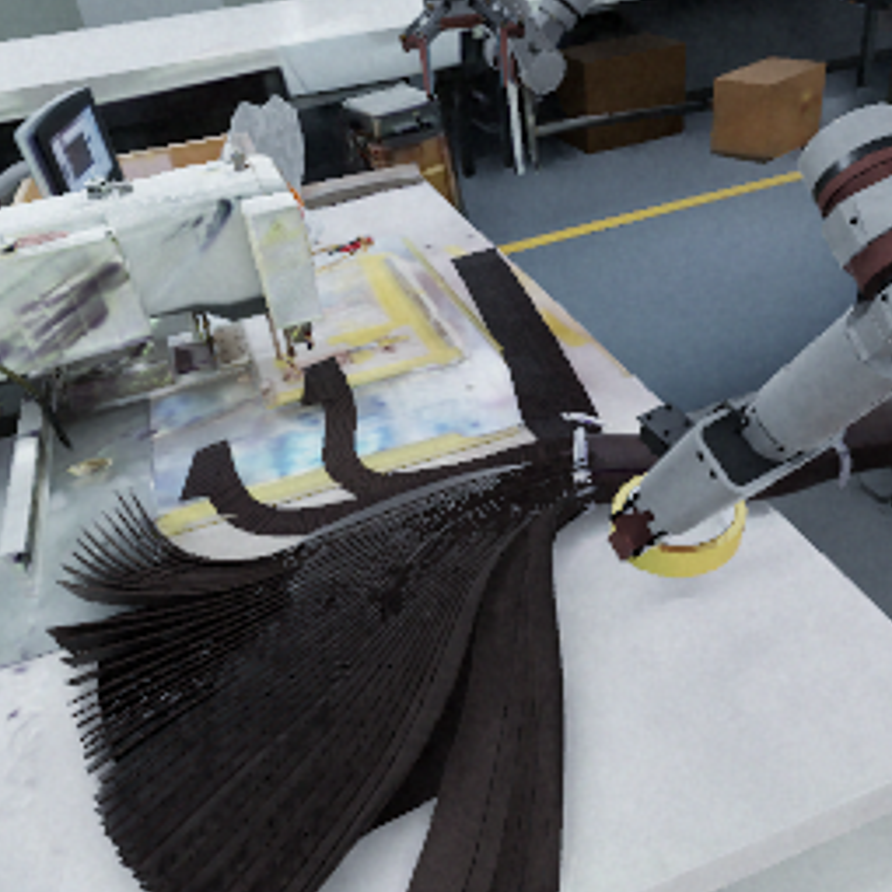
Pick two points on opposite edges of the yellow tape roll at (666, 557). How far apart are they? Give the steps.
Physical span ≈ 7.3 cm
Edge pixels: (652, 573), (744, 527)
Span in pixels = √((744 - 652)² + (573 - 527)²) = 103 px
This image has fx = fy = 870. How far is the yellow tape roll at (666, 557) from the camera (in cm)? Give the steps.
Depth = focal length × physical span / span in pixels = 870 × 7.3 / 103 = 61.7 cm
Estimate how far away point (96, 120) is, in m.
1.182
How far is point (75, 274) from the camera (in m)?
0.812
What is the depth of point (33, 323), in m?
0.822
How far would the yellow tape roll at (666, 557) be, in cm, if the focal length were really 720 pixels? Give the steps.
Depth = focal length × physical span / span in pixels = 720 × 7.3 / 103 = 51.0 cm
